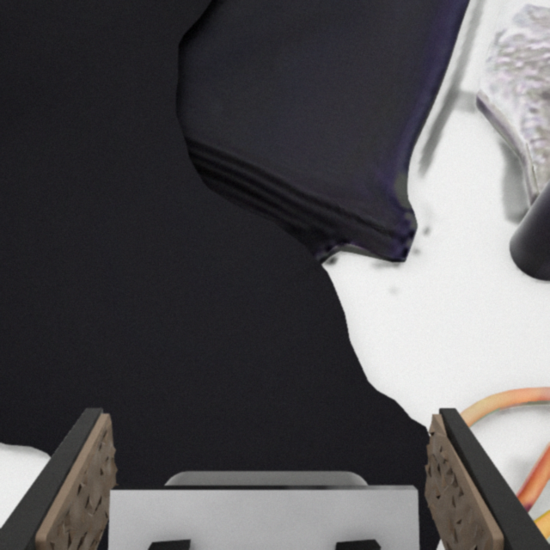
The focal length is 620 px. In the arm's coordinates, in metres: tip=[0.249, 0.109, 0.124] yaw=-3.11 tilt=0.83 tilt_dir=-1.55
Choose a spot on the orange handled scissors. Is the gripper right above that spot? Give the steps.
Orange handled scissors: at (479, 413)
Where the gripper would land: (269, 537)
Offset right in the picture: about 0.107 m
Offset up in the picture: about 0.059 m
Picture right, in the arm's axes = (cos(yaw), sin(yaw)) = (cos(-3.11), sin(-3.11)) = (-1.000, -0.032)
Picture up, in the arm's axes = (-sin(yaw), cos(yaw)) = (0.032, -1.000)
Move = offset right * picture right + offset up * picture up = 0.107 * (-1.000, -0.032) + 0.059 * (0.032, -1.000) = (-0.105, -0.062) m
Target = tip + move = (0.249, 0.109) + (-0.105, -0.062) = (0.144, 0.047) m
Length of the move = sqrt((-0.105)^2 + (-0.062)^2) = 0.122 m
Lined up (within 0.02 m)? 0.122 >= 0.02, so no
